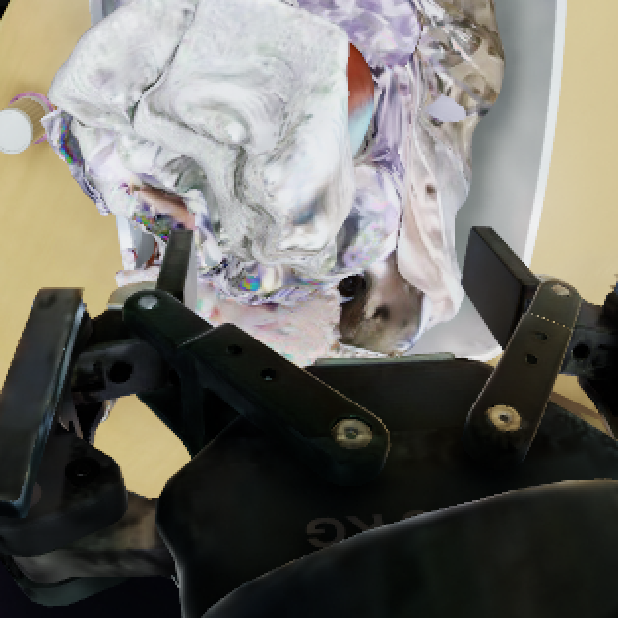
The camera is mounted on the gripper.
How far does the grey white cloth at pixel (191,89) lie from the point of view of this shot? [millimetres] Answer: Roughly 218 mm.
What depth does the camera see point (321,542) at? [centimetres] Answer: Roughly 6.9 cm.
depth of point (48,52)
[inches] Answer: Roughly 15.3 in.
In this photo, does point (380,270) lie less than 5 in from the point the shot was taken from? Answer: No.
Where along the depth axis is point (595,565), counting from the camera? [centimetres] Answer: Roughly 3.9 cm.
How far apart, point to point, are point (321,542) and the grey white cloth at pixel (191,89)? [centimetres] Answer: Roughly 20.4 cm.
